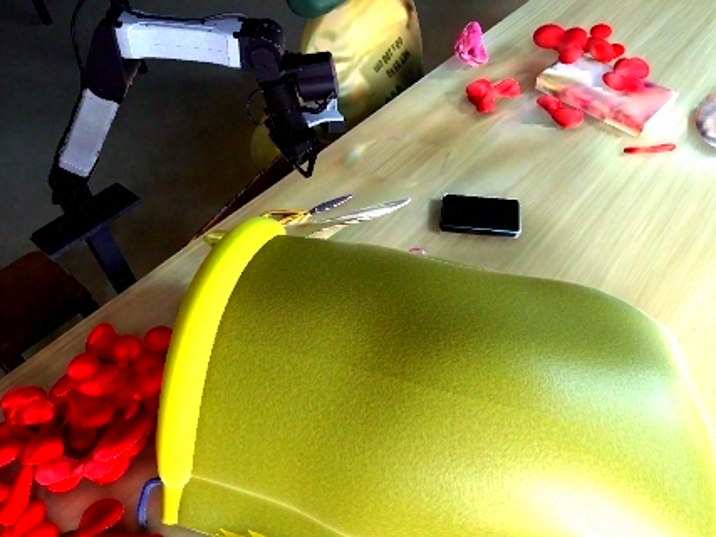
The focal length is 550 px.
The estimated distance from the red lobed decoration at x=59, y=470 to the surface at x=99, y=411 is 9.0 cm.
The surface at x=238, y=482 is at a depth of 63.8 cm.
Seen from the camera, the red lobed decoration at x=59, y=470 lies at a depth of 75.3 cm.
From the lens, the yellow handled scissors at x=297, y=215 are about 111.9 cm away.
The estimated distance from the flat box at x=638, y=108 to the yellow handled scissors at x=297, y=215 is 83.1 cm.
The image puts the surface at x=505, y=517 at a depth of 55.7 cm.
